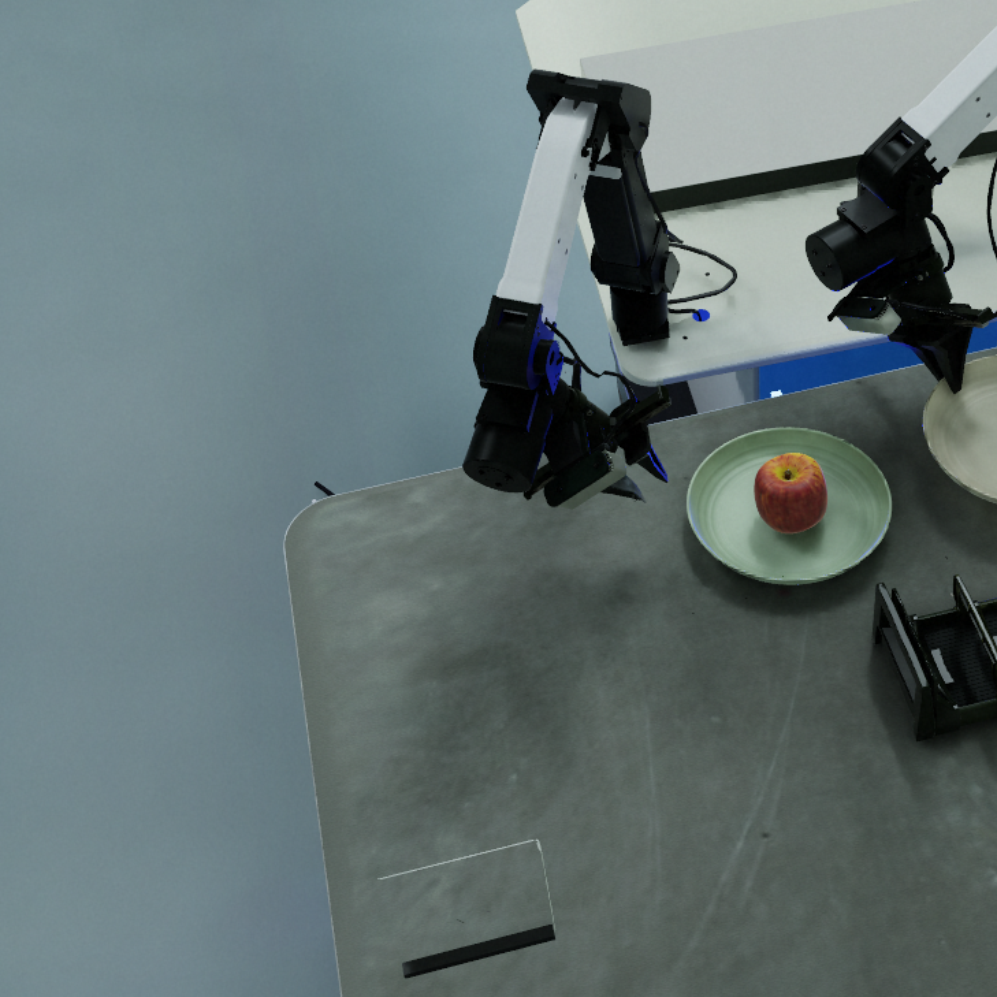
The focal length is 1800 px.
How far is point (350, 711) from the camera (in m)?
1.626
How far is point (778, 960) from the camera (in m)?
1.431
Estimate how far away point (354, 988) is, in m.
1.436
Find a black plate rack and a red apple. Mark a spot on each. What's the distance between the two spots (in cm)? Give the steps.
Black plate rack: pixel (953, 657), depth ≈ 161.7 cm
Red apple: pixel (789, 494), depth ≈ 169.2 cm
Gap in the image plane ≈ 19.8 cm
Depth gap = 169.2 − 161.7 = 7.5 cm
Straight-line distance = √(gap in the image plane² + depth gap²) = √(19.8² + 7.5²) = 21.2 cm
